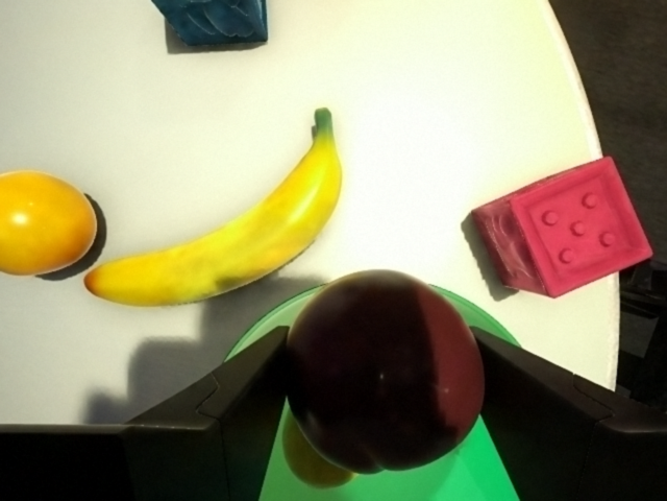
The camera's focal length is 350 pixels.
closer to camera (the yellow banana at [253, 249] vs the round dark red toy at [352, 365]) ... The round dark red toy.
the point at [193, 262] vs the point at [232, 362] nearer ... The point at [232, 362].
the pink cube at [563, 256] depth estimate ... 17 centimetres.
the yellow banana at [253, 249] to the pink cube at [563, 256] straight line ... 16 centimetres.
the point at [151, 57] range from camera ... 23 centimetres.
